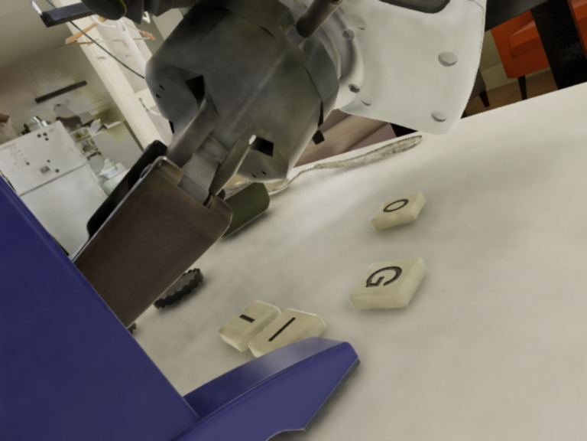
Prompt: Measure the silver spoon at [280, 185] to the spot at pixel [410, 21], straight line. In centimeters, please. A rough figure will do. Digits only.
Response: 25

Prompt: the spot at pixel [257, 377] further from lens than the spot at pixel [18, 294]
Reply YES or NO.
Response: YES.

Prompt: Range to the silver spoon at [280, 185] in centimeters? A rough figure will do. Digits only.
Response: 39

